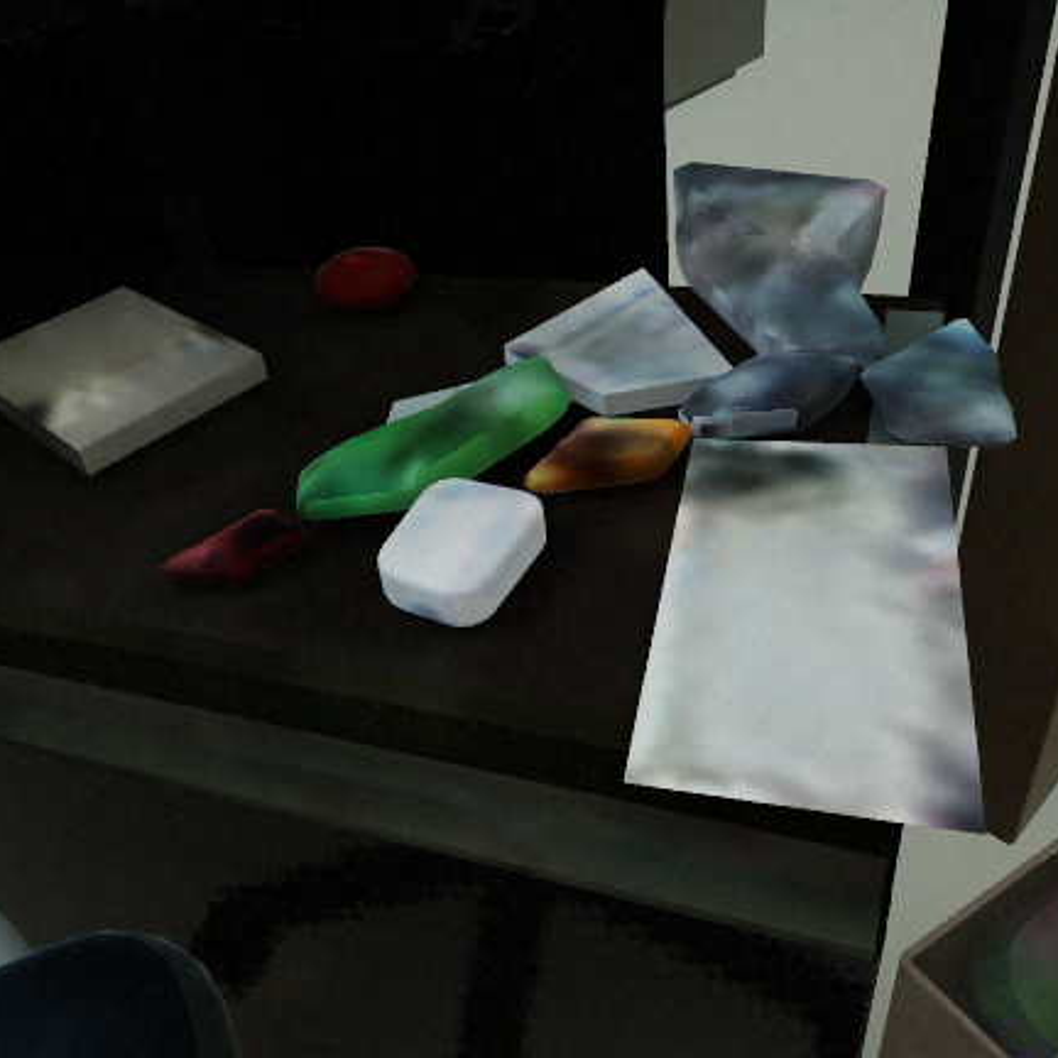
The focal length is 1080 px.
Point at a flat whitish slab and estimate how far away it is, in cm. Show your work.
Position in the image: (824, 581)
Opposite edges: (661, 596), (967, 641)
Apparent size = √((967 − 661)² + (641 − 596)²) = 309 px
True size ≈ 7.6 cm
Distance from the camera = focal length × true size ÷ apparent size = 1080 × 7.6 ÷ 309 = 26.6 cm
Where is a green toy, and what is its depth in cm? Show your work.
Position in the image: (456, 432)
Opposite edges: (296, 513), (563, 387)
Apparent size = √((563 − 296)² + (513 − 387)²) = 295 px
True size ≈ 10.0 cm
Distance from the camera = focal length × true size ÷ apparent size = 1080 × 10.0 ÷ 295 = 36.6 cm
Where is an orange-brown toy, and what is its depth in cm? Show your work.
Position in the image: (611, 442)
Opposite edges: (543, 459), (687, 441)
Apparent size = √((687 − 543)² + (459 − 441)²) = 145 px
True size ≈ 4.8 cm
Distance from the camera = focal length × true size ÷ apparent size = 1080 × 4.8 ÷ 145 = 35.8 cm
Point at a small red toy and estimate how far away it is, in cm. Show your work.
Position in the image: (248, 557)
Opposite edges: (187, 580), (291, 522)
Apparent size = √((291 − 187)² + (580 − 522)²) = 119 px
True size ≈ 3.6 cm
Distance from the camera = focal length × true size ÷ apparent size = 1080 × 3.6 ÷ 119 = 32.7 cm
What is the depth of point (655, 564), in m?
0.32
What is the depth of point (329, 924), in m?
0.35
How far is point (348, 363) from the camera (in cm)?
43.4
